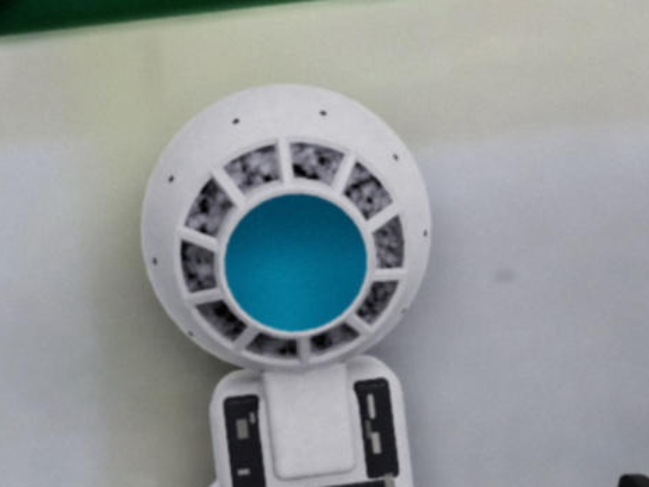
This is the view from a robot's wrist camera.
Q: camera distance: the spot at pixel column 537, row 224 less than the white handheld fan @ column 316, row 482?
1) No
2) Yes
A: 1
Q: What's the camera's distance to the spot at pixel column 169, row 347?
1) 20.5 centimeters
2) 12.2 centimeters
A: 1
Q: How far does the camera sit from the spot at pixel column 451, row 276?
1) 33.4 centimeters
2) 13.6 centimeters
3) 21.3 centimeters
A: 3
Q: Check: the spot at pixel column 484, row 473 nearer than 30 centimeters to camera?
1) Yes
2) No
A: 1
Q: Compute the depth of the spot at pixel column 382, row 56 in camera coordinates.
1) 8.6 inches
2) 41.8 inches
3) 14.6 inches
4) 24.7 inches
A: 1
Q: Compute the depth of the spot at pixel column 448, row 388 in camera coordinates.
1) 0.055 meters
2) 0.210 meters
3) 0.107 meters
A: 2
